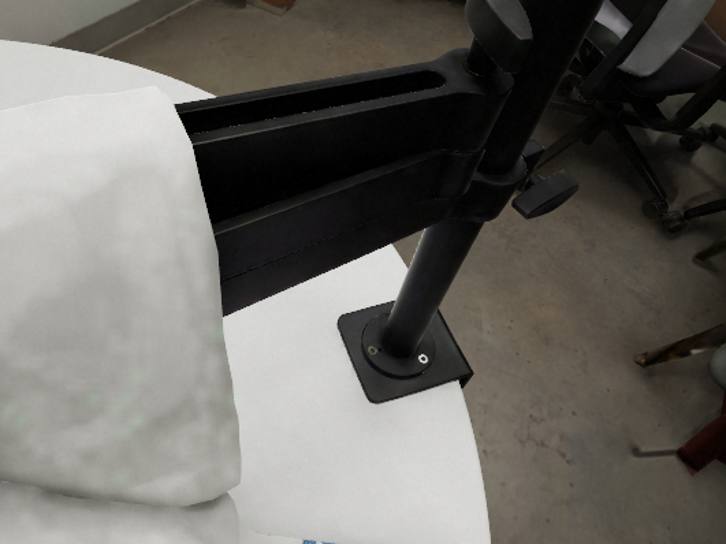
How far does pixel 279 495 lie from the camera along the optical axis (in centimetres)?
30.9

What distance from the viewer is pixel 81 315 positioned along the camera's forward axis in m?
0.130

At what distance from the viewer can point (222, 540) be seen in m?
0.234

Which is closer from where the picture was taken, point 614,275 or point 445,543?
point 445,543

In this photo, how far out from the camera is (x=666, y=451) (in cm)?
114.9

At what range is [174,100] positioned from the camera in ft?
1.694

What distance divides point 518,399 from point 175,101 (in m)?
0.976

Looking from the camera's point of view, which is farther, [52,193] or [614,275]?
[614,275]

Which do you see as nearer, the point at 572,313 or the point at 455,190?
the point at 455,190

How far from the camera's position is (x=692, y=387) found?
49.84 inches

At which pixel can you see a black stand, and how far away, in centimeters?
(326,149), 15.8 centimeters

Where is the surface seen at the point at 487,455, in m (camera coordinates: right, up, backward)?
(0.266, -0.395, -1.075)

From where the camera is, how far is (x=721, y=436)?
1154mm

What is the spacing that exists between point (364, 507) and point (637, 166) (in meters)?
1.622

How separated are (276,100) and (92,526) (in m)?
0.164

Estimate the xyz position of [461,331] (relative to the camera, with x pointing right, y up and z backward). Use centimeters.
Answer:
(24.4, -14.9, -125.7)

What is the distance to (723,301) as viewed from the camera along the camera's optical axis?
145.9 cm

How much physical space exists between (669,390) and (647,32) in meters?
0.861
